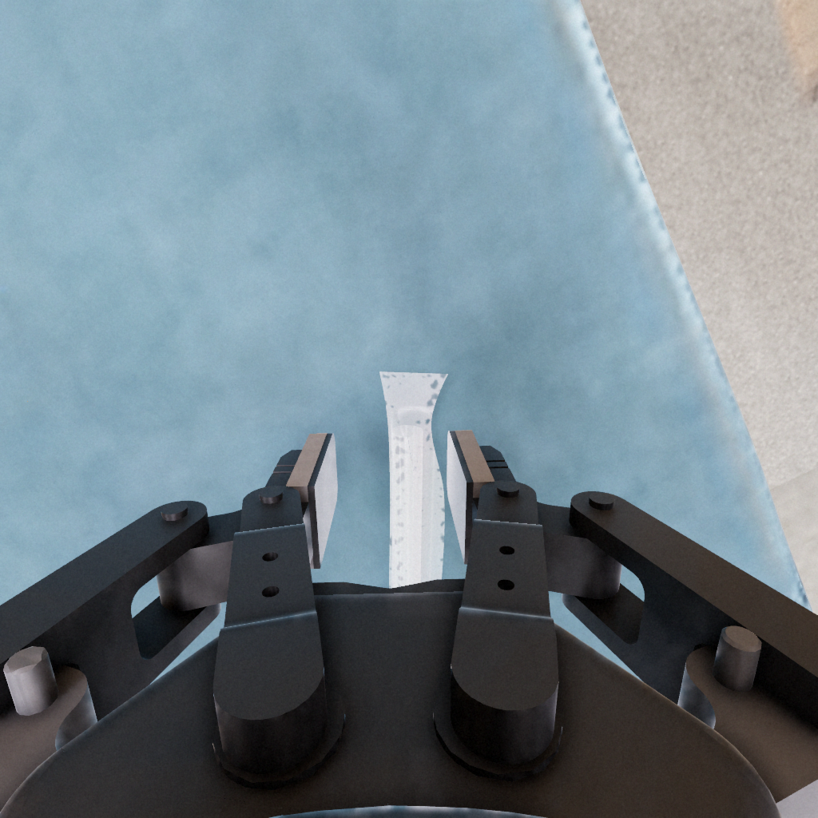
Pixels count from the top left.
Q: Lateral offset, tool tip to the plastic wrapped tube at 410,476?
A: Roughly 0.6 cm to the right for the plastic wrapped tube at 410,476.
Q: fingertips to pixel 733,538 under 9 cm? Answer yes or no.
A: No
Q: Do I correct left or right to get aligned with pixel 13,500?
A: For pixel 13,500, it's left.
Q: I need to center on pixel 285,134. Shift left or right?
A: From what I can see, left.
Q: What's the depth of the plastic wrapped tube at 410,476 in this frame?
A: 19.2 cm from the camera.
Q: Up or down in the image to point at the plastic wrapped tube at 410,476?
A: Down, in the camera frame.
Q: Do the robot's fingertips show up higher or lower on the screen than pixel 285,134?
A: The robot's fingertips are lower in the shot.
